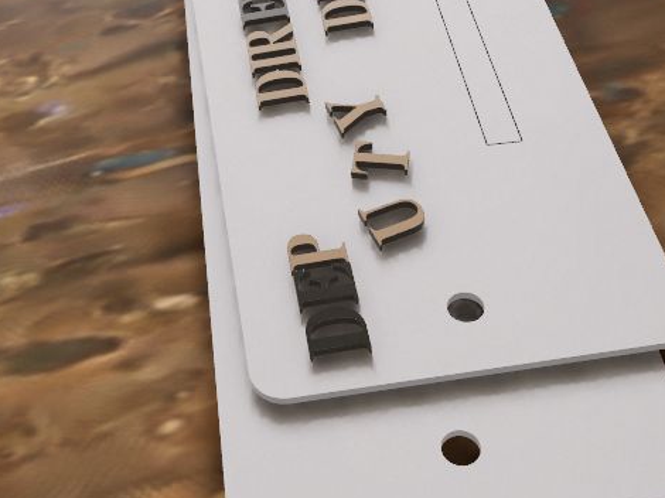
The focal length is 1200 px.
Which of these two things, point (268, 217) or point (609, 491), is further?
point (268, 217)

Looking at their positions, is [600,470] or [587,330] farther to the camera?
[587,330]

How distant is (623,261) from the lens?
36.4cm

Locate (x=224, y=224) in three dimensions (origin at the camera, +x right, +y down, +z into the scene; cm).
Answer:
(-3.5, -0.8, 38.4)

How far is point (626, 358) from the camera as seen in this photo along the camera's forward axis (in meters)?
0.347

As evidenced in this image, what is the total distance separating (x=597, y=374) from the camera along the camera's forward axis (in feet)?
1.128

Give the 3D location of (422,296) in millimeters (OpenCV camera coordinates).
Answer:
(26, 14, 359)

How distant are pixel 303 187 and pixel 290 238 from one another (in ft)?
0.070

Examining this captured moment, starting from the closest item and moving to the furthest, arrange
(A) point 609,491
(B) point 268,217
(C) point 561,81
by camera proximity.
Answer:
(A) point 609,491 → (B) point 268,217 → (C) point 561,81

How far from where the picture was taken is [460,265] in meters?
0.366

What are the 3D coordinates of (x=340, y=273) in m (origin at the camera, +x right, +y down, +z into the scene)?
(0.002, 0.007, 0.366)

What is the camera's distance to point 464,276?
363mm

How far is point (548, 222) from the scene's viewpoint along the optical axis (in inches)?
14.73

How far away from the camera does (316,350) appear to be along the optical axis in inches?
13.59

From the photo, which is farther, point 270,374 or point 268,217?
point 268,217

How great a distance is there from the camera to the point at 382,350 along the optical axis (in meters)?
0.348

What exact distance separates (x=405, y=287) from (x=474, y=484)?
0.210 ft

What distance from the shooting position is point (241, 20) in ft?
1.450

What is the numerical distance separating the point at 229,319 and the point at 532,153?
0.113 metres

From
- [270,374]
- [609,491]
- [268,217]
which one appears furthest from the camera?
[268,217]

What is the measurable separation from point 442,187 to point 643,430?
0.098m

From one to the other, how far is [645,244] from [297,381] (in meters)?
0.112

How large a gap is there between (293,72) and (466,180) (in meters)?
0.075
